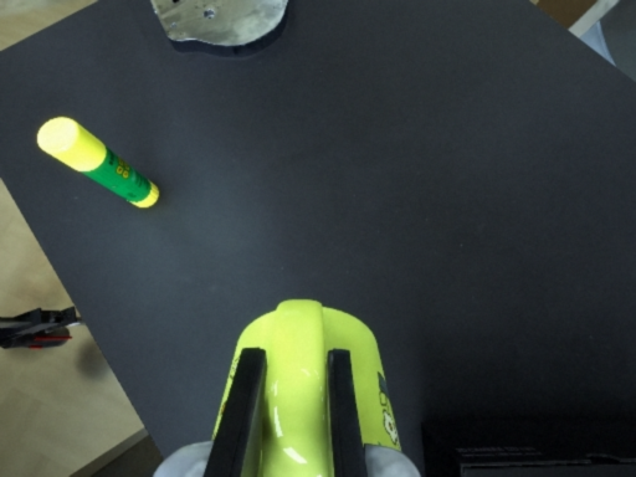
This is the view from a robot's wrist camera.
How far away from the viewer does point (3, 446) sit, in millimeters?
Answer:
roughly 892mm
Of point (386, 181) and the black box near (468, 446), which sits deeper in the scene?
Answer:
point (386, 181)
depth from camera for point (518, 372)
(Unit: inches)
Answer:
roughly 10.9in
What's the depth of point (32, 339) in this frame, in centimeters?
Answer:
roughly 38.6cm
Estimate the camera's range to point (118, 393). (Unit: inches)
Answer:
roughly 36.7in
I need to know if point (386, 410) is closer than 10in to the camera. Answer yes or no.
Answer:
yes
